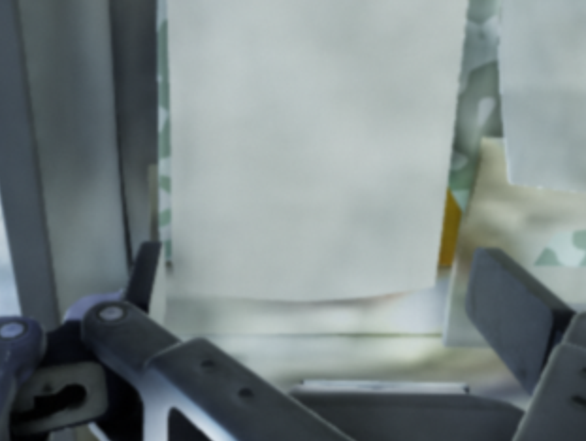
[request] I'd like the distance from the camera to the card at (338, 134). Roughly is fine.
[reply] 6 in
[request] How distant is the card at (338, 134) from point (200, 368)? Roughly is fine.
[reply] 4 in
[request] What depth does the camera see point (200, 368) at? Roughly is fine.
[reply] 3 in
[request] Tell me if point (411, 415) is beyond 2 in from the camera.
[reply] yes
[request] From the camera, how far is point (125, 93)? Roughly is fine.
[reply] 9 in
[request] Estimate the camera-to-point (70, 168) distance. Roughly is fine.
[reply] 6 in
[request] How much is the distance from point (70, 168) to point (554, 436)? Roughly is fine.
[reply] 5 in
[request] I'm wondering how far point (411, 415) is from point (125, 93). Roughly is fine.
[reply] 7 in
